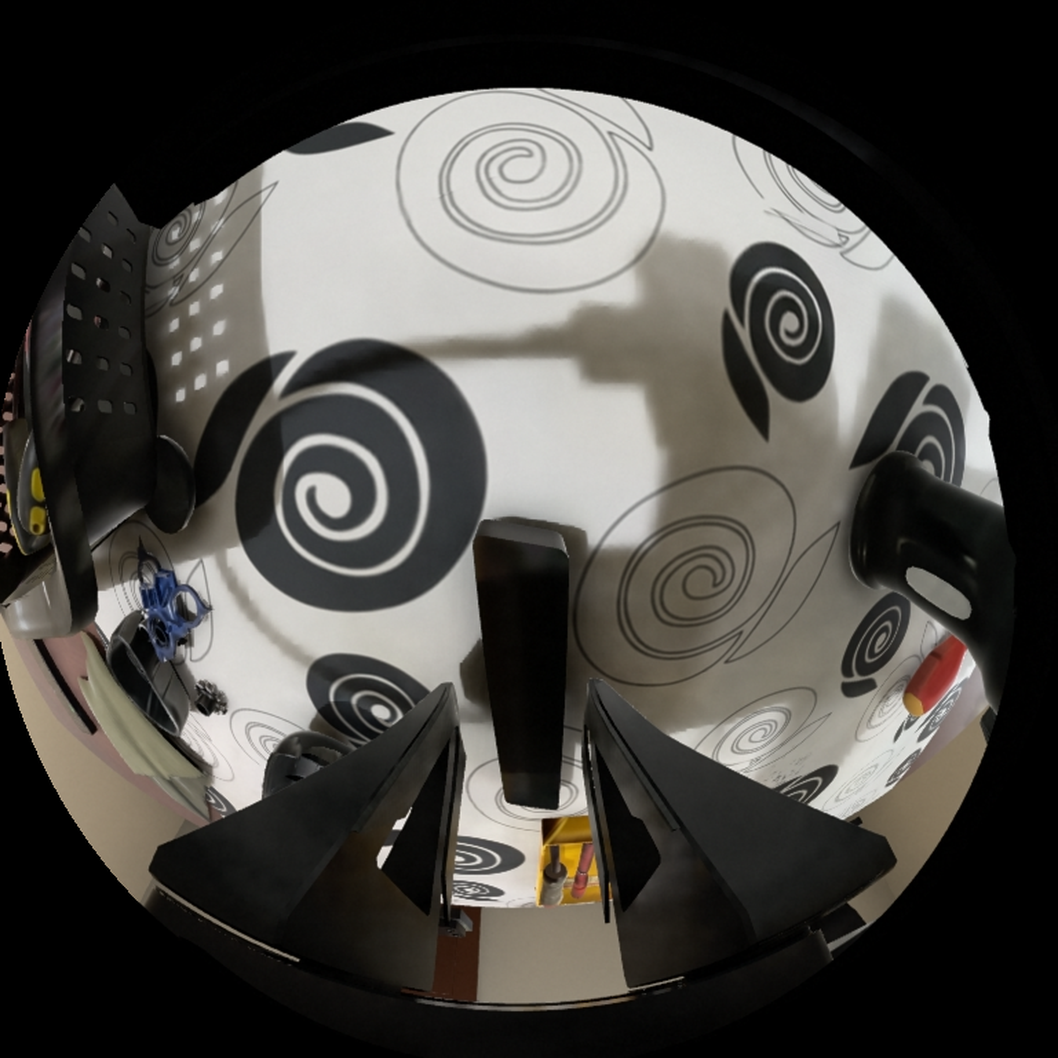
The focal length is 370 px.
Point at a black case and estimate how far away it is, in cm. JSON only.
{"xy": [515, 591], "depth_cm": 7.8}
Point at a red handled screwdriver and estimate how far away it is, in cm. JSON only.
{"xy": [926, 670], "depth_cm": 10.6}
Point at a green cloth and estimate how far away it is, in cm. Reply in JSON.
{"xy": [194, 785], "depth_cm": 14.0}
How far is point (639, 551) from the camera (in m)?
0.089
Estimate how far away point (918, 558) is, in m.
0.061
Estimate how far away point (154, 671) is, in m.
0.089
